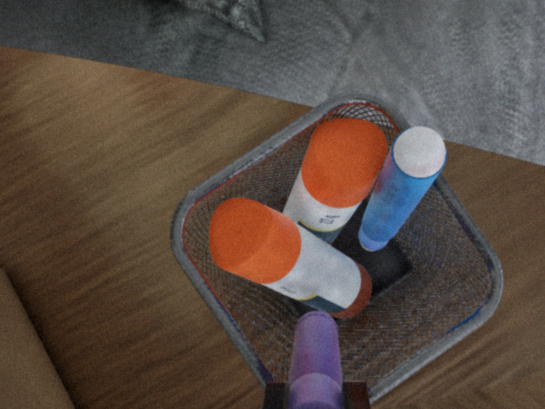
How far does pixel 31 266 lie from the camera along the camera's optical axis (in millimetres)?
372

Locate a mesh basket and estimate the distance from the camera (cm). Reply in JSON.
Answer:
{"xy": [385, 267], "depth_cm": 36.2}

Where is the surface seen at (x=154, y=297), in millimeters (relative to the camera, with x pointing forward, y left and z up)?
(368, 60, -47)

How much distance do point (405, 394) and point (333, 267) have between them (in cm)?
9.5

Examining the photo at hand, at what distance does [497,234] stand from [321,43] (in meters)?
0.50

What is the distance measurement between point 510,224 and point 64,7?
633 millimetres

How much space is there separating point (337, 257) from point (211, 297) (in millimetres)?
78

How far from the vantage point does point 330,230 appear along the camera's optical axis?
312 millimetres

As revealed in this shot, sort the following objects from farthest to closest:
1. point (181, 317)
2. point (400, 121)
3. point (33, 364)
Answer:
point (181, 317) → point (33, 364) → point (400, 121)

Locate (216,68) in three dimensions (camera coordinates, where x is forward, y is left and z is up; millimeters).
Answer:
(817, 63, 154)

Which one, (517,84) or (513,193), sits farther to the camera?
(517,84)

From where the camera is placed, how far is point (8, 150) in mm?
376

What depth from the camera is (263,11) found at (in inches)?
32.10

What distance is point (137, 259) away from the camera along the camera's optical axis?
37.0 cm

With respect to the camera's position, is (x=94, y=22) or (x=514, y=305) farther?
(x=94, y=22)

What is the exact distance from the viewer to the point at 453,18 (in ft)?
2.68

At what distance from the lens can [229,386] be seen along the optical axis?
0.36m

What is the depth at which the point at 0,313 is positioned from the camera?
1.115ft
